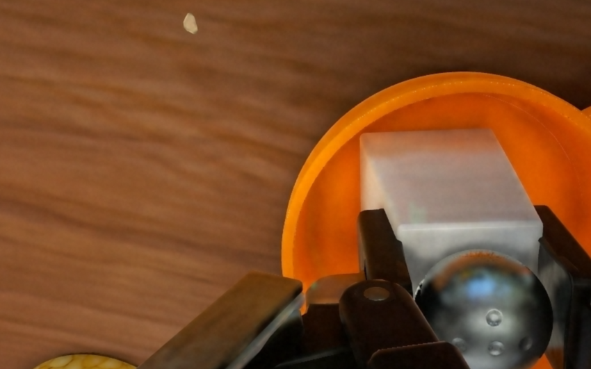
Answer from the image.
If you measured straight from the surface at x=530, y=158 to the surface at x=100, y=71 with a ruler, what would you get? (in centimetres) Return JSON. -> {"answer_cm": 12.1}
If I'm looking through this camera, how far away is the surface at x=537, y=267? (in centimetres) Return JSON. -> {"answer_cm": 15.1}
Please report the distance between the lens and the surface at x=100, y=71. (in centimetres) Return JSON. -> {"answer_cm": 20.9}
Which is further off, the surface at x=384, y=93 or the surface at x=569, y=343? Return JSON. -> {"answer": "surface at x=384, y=93"}
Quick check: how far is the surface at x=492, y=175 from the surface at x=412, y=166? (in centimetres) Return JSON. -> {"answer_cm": 1.8}
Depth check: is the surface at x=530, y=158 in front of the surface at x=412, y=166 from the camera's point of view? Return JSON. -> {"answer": false}
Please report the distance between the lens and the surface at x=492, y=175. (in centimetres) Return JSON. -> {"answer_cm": 16.9}
